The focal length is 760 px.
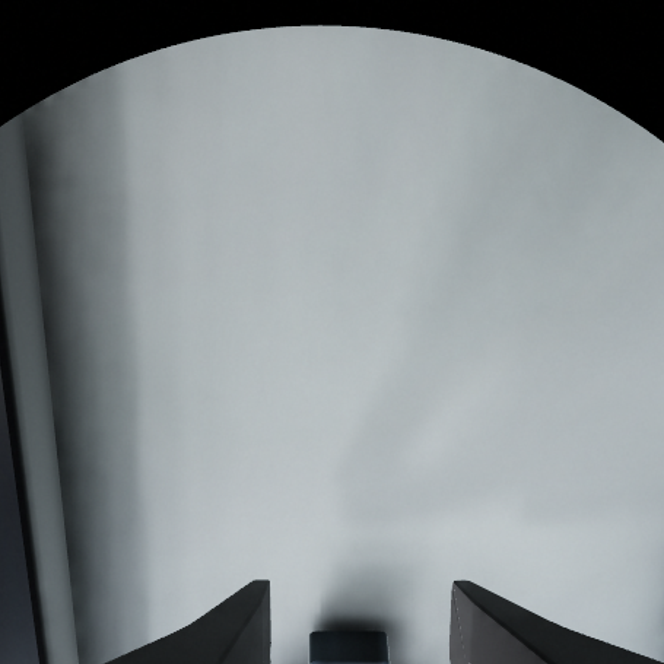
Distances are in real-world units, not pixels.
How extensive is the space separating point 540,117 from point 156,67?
0.190 feet

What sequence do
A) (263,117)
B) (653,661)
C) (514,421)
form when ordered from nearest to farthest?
(653,661) < (263,117) < (514,421)

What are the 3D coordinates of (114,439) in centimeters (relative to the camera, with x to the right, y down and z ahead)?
(-3.9, 2.0, 13.7)

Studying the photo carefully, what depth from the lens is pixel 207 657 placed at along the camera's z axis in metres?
0.08

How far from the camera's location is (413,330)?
0.13 m

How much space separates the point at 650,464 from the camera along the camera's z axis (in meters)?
0.14

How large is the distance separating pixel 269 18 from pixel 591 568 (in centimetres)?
15.5

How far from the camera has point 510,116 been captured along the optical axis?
0.379 feet

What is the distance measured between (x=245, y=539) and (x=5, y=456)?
52mm

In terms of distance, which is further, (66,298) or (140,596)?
(140,596)

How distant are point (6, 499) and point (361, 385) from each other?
2.36 inches

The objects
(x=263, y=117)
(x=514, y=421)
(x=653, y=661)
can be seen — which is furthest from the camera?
(x=514, y=421)

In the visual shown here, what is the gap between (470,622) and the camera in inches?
4.26

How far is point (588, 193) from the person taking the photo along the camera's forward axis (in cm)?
12.1

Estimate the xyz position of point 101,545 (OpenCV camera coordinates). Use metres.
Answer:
(-0.045, 0.041, 0.147)

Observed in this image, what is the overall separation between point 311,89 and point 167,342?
0.05m

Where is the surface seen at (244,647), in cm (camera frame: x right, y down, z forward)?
(-1.0, 3.8, 9.1)

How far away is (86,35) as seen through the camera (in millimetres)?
17

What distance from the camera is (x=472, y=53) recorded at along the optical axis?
11.2 cm

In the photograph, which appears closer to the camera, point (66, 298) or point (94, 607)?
point (66, 298)

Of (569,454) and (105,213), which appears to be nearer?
(105,213)

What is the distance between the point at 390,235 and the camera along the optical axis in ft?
0.40

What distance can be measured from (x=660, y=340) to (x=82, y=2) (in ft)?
0.43
